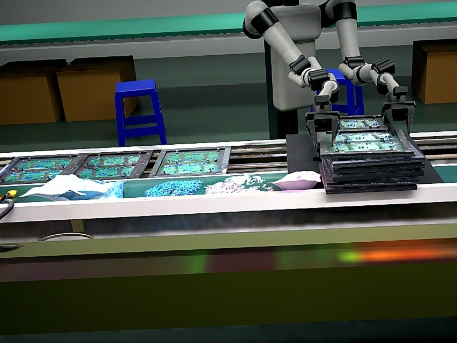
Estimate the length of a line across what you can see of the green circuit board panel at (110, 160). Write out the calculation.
Real span ≈ 17.8 cm
Opposite edges: (90, 161), (138, 159)
Span in pixels = sqrt((138 - 90)^2 + (161 - 159)^2) = 48 px
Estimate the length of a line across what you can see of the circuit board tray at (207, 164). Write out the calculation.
Real span ≈ 26.2 cm
Opposite edges: (154, 163), (229, 160)
Span in pixels = sqrt((229 - 154)^2 + (163 - 160)^2) = 75 px
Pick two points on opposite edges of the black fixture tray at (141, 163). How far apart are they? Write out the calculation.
Real span ≈ 26.6 cm
Opposite edges: (72, 167), (147, 164)
Span in pixels = sqrt((147 - 72)^2 + (167 - 164)^2) = 75 px
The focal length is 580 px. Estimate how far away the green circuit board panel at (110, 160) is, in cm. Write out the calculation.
Distance from the camera = focal length * real span / span in pixels = 580 * 17.8 / 48 = 215.1 cm
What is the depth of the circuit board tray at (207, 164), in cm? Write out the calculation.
Distance from the camera = focal length * real span / span in pixels = 580 * 26.2 / 75 = 202.6 cm
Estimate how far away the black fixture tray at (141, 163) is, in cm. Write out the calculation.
Distance from the camera = focal length * real span / span in pixels = 580 * 26.6 / 75 = 205.7 cm
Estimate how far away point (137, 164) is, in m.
2.047
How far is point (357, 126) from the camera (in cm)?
202.1
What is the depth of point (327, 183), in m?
1.638
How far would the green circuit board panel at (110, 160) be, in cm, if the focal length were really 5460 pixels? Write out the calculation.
Distance from the camera = focal length * real span / span in pixels = 5460 * 17.8 / 48 = 2024.8 cm
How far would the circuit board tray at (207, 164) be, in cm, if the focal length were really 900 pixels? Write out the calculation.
Distance from the camera = focal length * real span / span in pixels = 900 * 26.2 / 75 = 314.4 cm
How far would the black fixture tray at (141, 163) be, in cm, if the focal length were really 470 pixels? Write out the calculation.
Distance from the camera = focal length * real span / span in pixels = 470 * 26.6 / 75 = 166.7 cm
